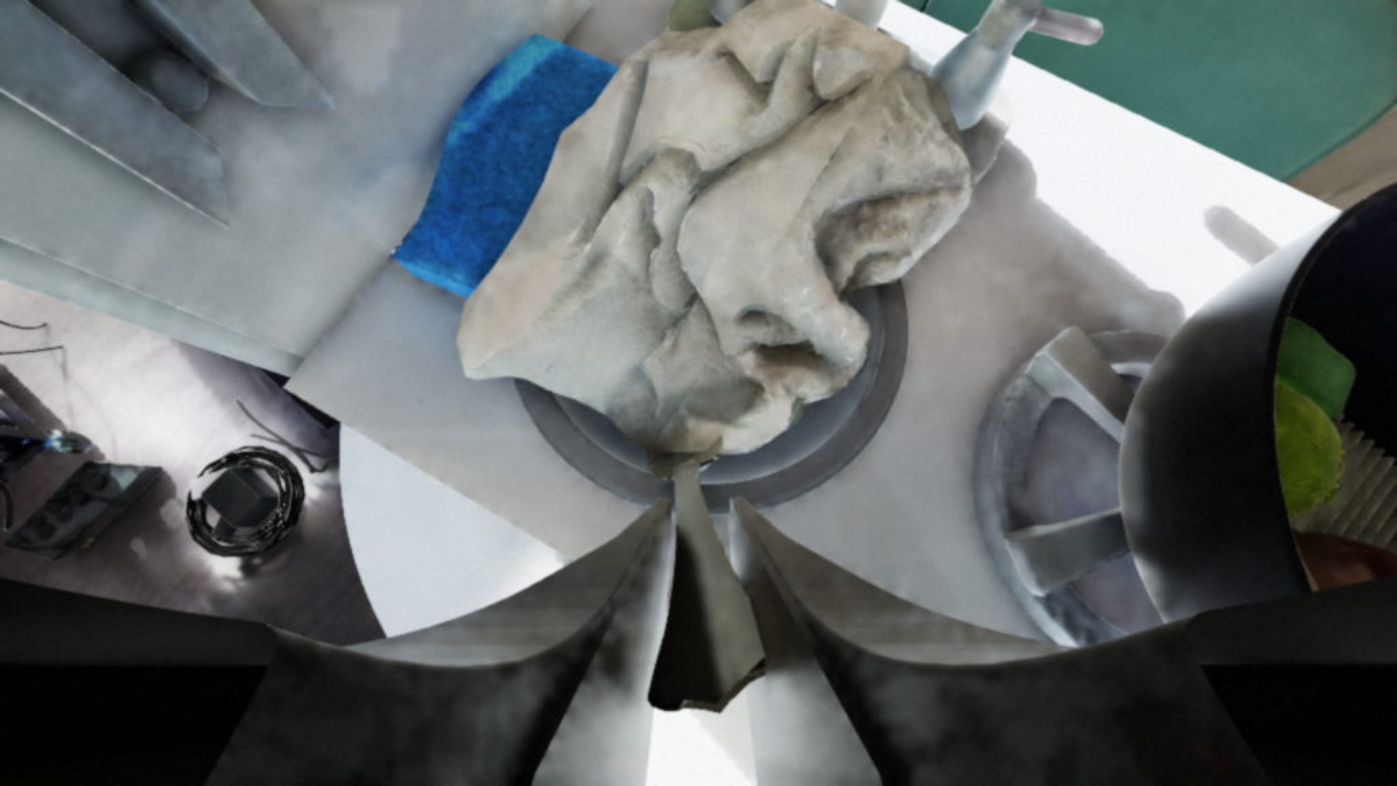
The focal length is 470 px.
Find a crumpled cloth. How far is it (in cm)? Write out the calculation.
Position in the image: (851, 168)
Opposite edges: (605, 415), (861, 23)
Size in pixels = sqrt((861 - 605)^2 + (415 - 23)^2) = 468 px
Physical size ≈ 15.8 cm
Distance = focal length * physical size / size in pixels = 470 * 15.8 / 468 = 15.9 cm
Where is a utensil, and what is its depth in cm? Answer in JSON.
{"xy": [701, 674], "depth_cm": 7.1}
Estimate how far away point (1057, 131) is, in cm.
22.4
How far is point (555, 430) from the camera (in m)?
0.178
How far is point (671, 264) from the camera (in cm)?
17.6
